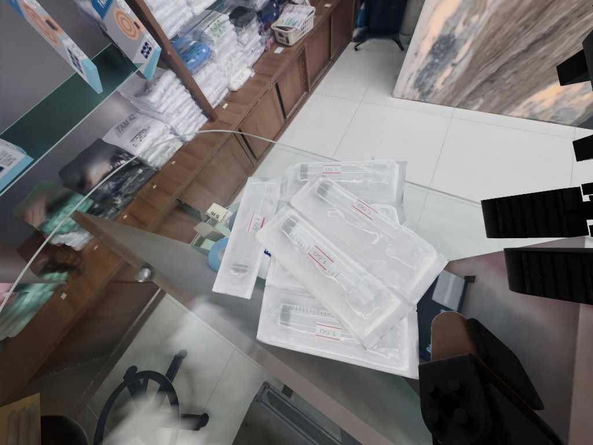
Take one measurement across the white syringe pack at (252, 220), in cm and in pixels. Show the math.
True size ≈ 14.7 cm
Edge pixels: (231, 295), (265, 177)
Apparent size = √((265 - 231)² + (295 - 177)²) = 123 px
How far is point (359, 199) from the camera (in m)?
0.154
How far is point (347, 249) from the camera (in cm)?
16.4
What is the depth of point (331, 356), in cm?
15.7
